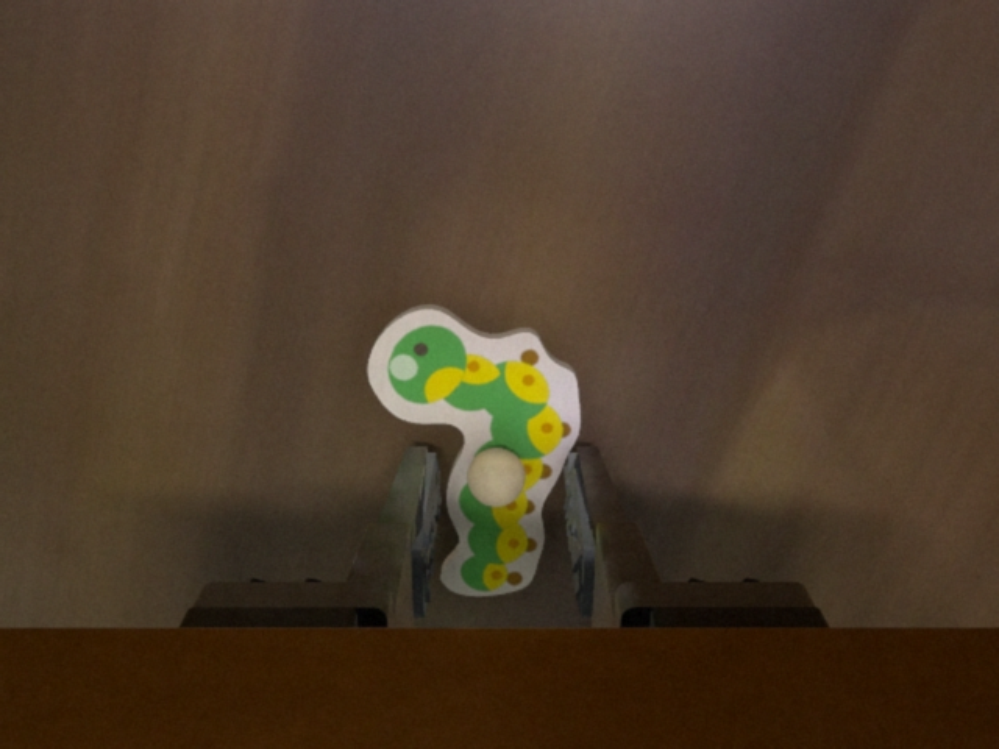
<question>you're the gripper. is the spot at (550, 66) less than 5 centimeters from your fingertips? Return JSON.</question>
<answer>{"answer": false}</answer>
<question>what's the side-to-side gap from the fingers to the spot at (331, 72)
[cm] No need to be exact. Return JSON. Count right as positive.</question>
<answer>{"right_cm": -3}</answer>
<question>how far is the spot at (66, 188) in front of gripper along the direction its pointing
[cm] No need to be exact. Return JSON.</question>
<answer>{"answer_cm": 1}</answer>
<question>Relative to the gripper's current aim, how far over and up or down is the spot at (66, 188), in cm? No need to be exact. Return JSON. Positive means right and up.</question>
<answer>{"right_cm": -9, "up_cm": 6}</answer>
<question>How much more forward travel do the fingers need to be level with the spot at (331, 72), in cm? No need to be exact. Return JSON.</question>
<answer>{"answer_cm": 1}</answer>
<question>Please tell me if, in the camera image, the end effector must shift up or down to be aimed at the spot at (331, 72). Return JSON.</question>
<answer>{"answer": "up"}</answer>
